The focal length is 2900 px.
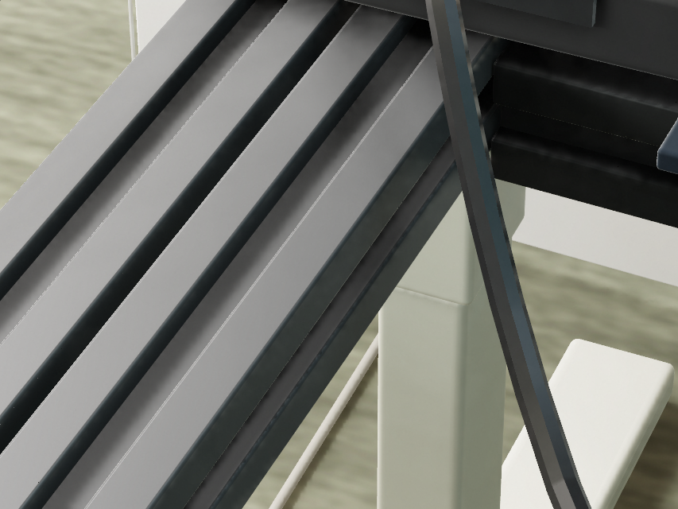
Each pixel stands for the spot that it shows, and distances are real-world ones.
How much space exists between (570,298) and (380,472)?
45.0cm

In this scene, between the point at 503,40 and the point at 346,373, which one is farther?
the point at 346,373

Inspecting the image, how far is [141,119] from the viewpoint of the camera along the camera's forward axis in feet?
1.887

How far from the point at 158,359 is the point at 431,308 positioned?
74.9cm

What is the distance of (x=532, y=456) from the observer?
63.71 inches

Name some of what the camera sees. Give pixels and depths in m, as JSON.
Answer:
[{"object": "dark strip", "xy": [547, 435], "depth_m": 0.520}]

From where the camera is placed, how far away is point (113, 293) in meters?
0.535

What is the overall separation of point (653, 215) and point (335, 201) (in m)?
0.083

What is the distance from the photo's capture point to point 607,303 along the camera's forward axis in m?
1.769

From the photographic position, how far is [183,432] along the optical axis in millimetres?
502

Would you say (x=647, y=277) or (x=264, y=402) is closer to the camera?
(x=264, y=402)

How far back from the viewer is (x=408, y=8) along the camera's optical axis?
1.957 ft

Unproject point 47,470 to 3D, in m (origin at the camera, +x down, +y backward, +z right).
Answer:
(0.037, -0.495, -0.050)

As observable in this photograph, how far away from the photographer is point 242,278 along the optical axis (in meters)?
0.542

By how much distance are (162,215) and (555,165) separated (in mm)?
97

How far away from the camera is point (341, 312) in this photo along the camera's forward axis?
0.557m

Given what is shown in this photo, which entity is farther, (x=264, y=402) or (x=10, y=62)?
(x=10, y=62)

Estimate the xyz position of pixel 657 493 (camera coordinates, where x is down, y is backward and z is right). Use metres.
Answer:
(0.135, -1.641, 0.180)
